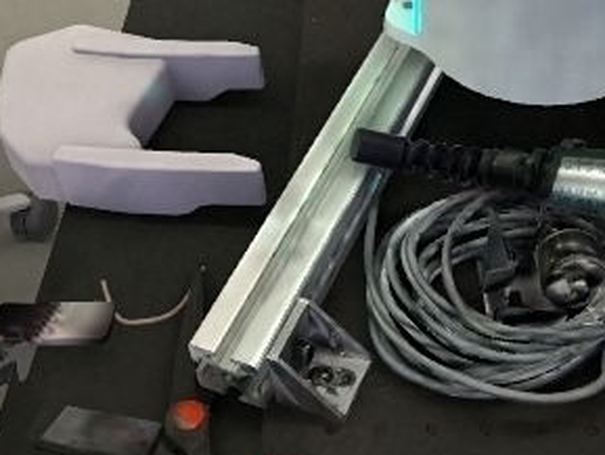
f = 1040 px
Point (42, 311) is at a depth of 0.590 metres.
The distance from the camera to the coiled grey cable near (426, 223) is 0.565 metres.
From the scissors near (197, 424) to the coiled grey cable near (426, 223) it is 0.161 metres.
